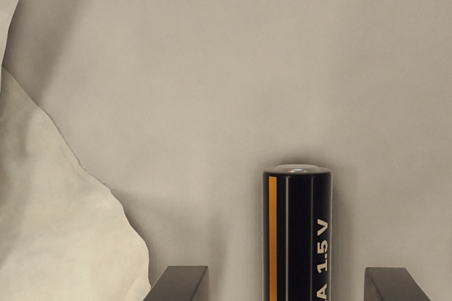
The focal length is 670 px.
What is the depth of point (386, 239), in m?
0.151
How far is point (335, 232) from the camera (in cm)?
15.1
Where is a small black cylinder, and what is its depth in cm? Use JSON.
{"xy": [291, 260], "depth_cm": 13.7}
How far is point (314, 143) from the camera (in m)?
0.146
